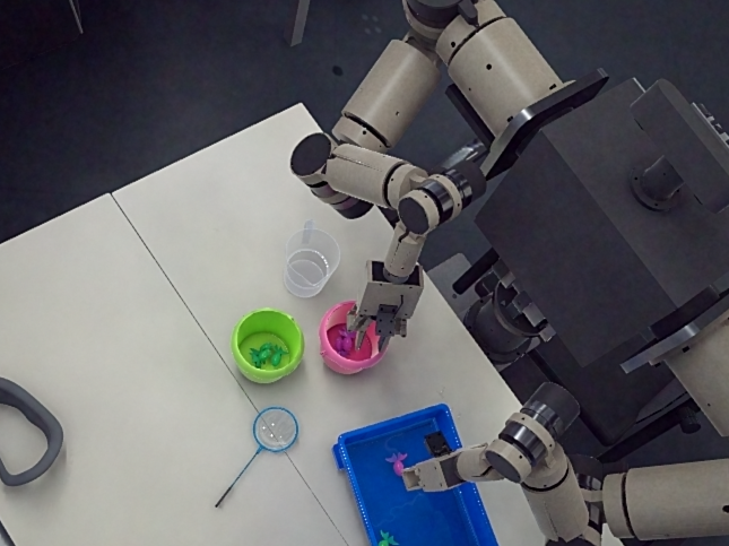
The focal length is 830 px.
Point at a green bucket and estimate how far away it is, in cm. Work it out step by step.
Pixel: (279, 322)
Edges: (235, 360), (300, 327)
Span in the image = sqrt((300 - 235)^2 + (360 - 327)^2) = 73 px
Physical span: about 11.7 cm
Distance = focal length * physical span / span in the image = 830 * 11.7 / 73 = 133.0 cm
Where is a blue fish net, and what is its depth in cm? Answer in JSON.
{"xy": [269, 424], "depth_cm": 137.2}
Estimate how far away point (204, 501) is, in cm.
131.5
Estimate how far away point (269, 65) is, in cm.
250.2
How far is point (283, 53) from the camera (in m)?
2.527
